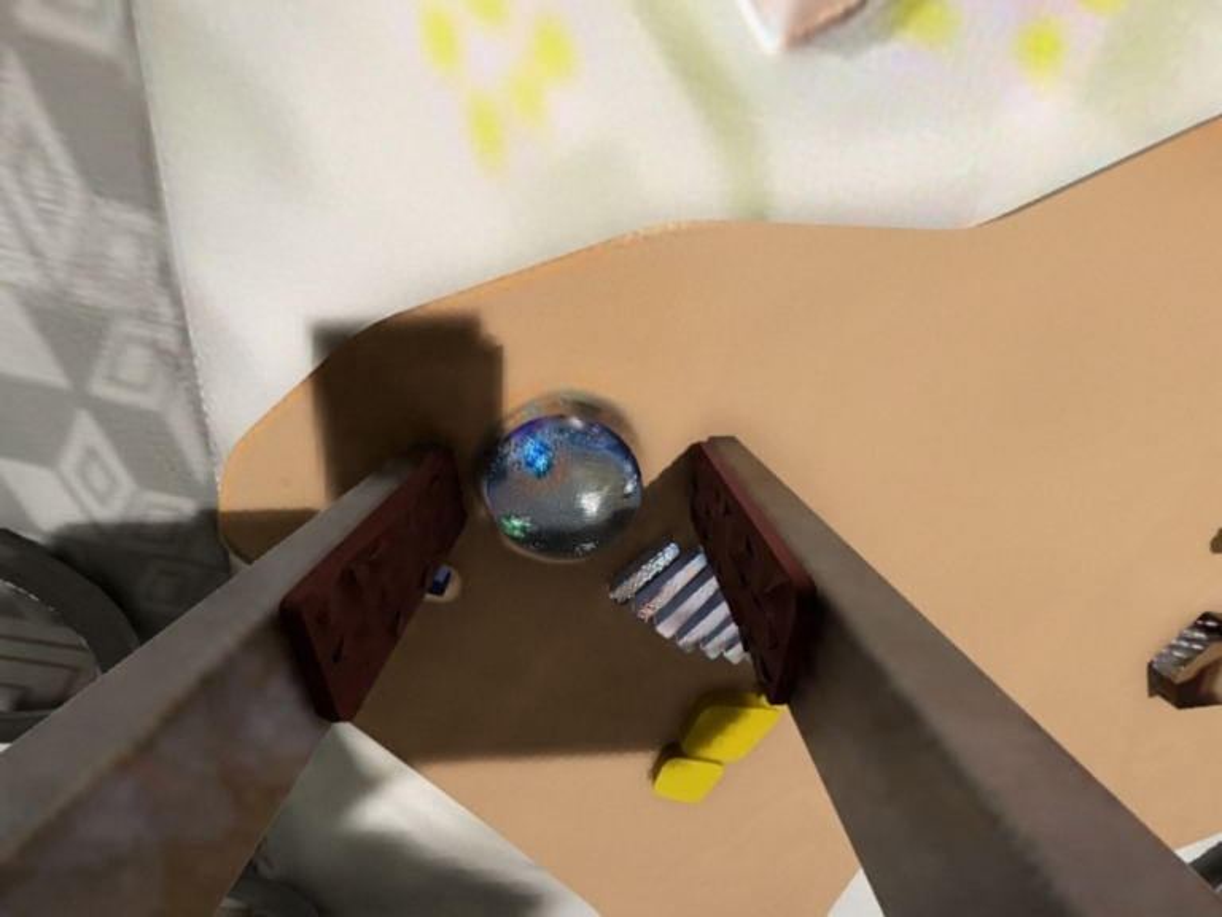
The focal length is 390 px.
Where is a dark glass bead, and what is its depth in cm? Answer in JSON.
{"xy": [564, 507], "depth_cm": 6.4}
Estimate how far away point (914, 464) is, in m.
0.076
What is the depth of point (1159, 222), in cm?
6.2
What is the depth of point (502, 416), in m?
0.070
